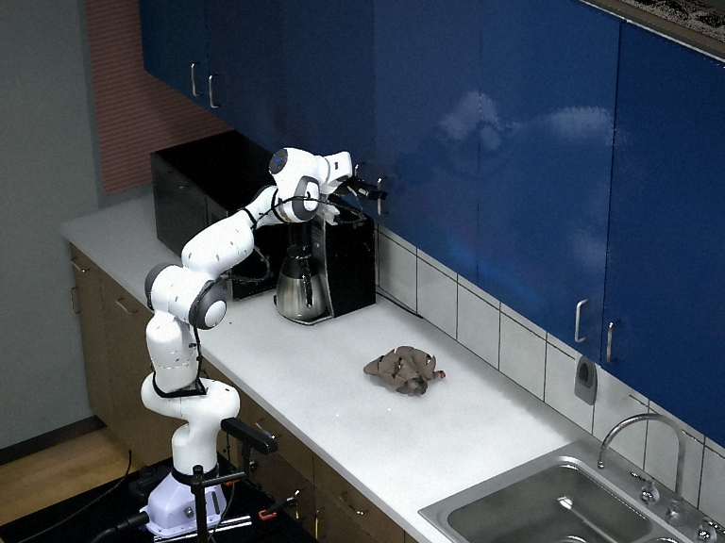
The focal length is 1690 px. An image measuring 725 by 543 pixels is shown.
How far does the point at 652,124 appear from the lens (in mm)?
3460

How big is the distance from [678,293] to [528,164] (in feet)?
1.668

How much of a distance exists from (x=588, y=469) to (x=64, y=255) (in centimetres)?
218.1

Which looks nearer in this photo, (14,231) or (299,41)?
(299,41)

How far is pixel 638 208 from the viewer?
140.81 inches

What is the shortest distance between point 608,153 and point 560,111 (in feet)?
0.538

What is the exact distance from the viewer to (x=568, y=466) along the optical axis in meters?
4.497

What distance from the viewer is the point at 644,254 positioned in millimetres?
3605

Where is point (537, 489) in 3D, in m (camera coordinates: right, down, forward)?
(0.463, 0.578, 4.484)

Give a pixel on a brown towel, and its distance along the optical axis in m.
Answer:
(413, 361), 4.806 m

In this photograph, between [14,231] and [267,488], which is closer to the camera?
[267,488]

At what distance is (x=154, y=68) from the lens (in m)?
5.375

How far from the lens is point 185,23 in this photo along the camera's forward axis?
509.8 cm

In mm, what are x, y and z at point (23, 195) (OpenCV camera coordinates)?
(-1127, -252, 5624)

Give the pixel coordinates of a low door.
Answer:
(99, 391)

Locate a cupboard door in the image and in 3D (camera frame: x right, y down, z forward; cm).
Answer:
(420, 136), at (14.4, -33.6, 419.6)

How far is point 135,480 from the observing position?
4549 mm

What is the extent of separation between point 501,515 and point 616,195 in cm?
115.6

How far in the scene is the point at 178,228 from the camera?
542.4cm
